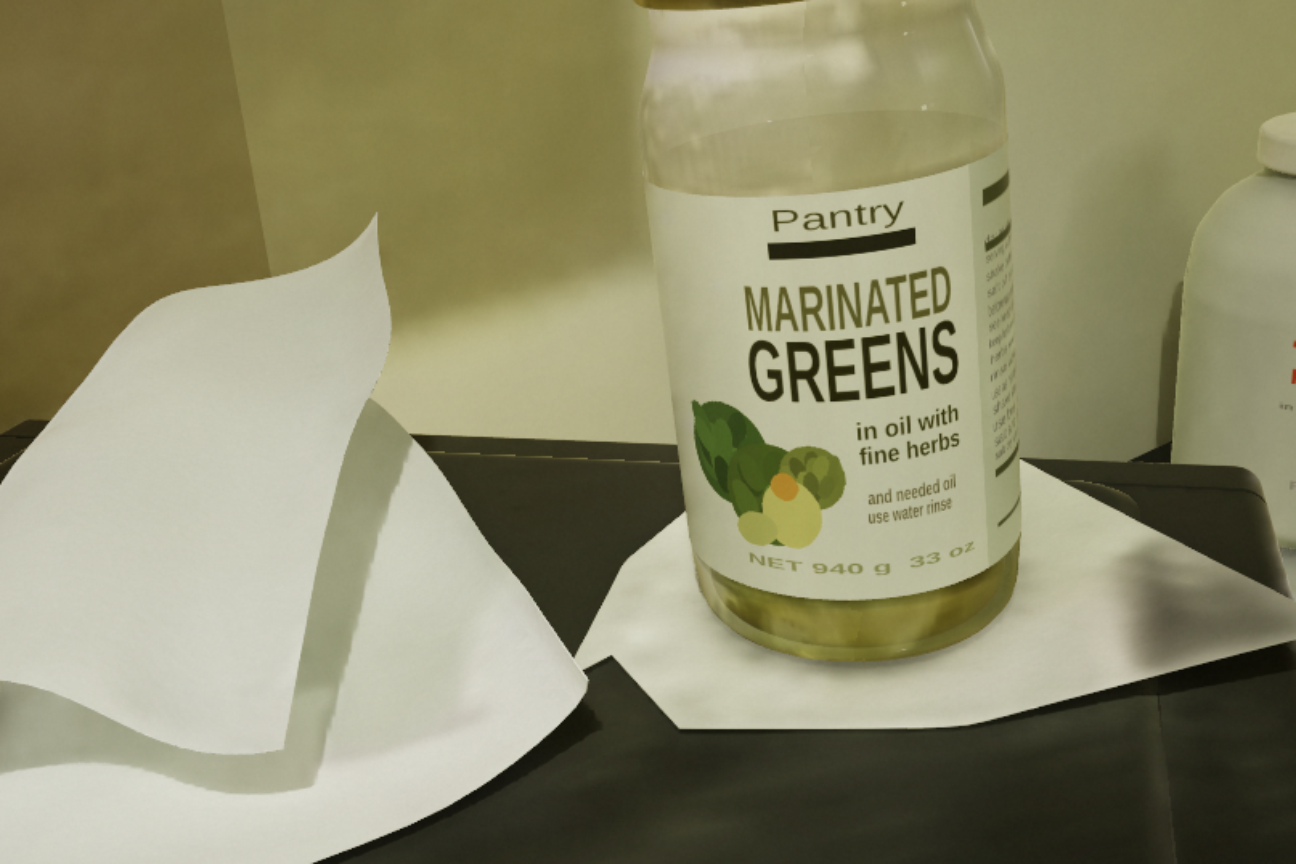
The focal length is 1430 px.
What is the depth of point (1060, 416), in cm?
116.2
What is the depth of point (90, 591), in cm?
34.5
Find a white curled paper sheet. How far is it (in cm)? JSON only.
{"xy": [73, 744], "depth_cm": 37.0}
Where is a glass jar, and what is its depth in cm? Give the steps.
Position in the image: (869, 174)
Endpoints: (660, 312), (1013, 275)
Span in the image = √((1013 − 660)² + (312 − 275)²) = 355 px
True span ≈ 8.8 cm
Distance = focal length × true span / span in the image = 1430 × 8.8 / 355 = 35.4 cm
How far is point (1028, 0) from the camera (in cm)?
100.8
